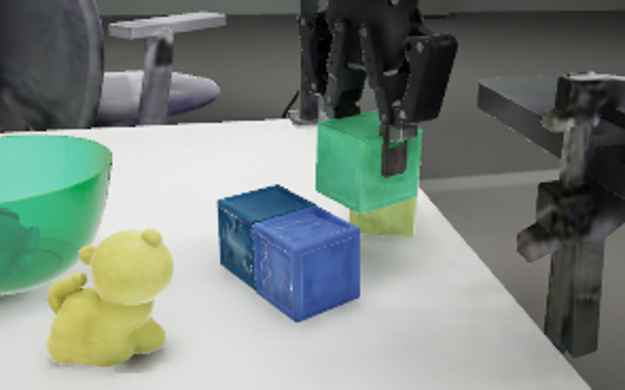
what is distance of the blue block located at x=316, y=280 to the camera around 479 mm
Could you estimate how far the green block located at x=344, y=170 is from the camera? around 498 mm
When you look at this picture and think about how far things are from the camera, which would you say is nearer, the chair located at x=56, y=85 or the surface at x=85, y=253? the surface at x=85, y=253
